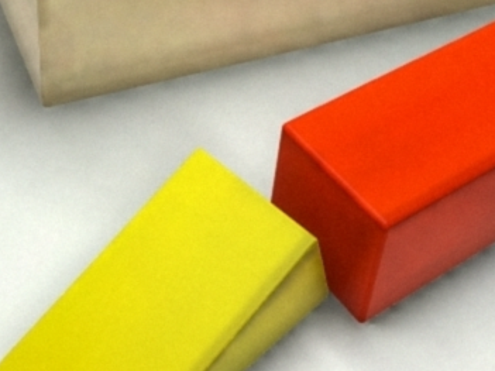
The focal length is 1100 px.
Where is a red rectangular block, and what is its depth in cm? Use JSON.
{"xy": [447, 186], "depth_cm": 19.7}
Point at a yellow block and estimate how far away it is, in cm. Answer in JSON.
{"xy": [202, 253], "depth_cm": 19.7}
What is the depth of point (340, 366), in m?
0.20
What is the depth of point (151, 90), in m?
0.25
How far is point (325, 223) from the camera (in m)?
0.21
